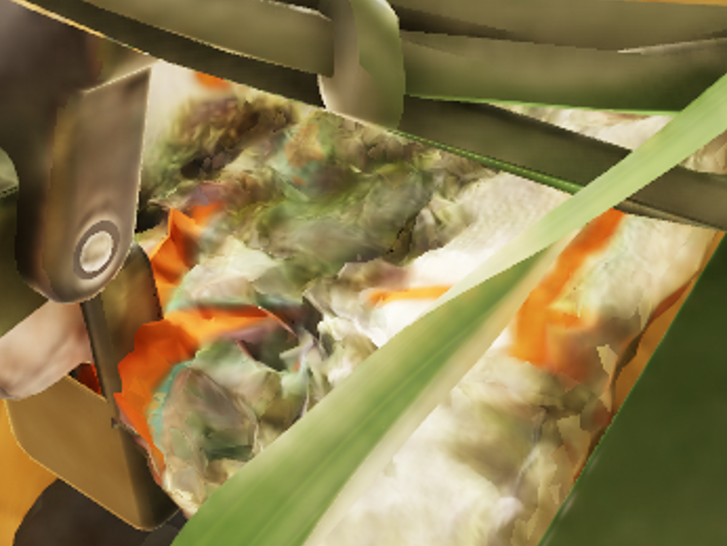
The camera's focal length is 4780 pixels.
Relative to the camera, is the point at (349, 66) nearer than the point at (221, 334)?
Yes.
Tell me the distance between the camera and the point at (364, 26). Answer in centimeters. Digits only.
33.2
Identify whichever of the point at (259, 372) and the point at (547, 97) lies farther from the camera.
point at (259, 372)
is the point at (694, 376) more distant from the lens than the point at (427, 496)
No.
